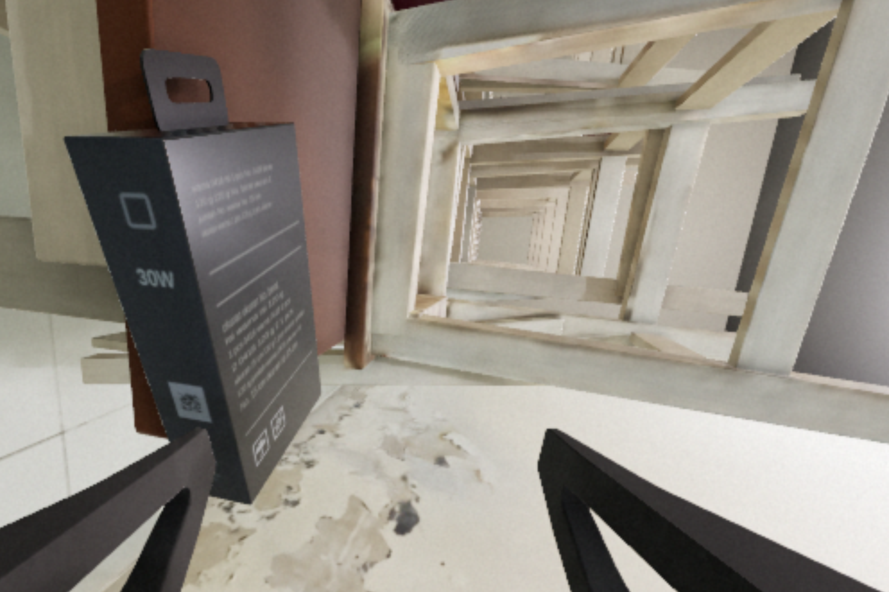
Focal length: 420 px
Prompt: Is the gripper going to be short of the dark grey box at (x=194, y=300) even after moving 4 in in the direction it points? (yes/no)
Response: No

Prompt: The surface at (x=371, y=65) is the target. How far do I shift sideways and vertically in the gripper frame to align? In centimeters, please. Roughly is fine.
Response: Left 1 cm and up 11 cm

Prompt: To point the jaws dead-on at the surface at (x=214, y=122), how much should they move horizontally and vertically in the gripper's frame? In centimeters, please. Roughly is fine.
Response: Left 7 cm and up 7 cm

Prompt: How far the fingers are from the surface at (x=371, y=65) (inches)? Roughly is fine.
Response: Approximately 15 in

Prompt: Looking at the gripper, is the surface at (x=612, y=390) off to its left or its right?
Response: Right

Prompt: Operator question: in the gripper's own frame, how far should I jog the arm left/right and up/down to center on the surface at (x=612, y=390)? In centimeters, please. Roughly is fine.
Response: Right 21 cm and down 14 cm

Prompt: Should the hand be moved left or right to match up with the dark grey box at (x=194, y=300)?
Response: Left

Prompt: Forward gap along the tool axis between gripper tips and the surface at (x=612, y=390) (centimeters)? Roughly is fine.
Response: Approximately 22 cm

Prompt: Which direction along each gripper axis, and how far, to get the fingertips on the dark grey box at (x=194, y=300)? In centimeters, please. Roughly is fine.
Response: Left 6 cm, up 2 cm and forward 5 cm

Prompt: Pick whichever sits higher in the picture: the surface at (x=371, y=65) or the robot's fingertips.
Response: The surface at (x=371, y=65)

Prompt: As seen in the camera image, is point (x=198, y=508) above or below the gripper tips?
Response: Below

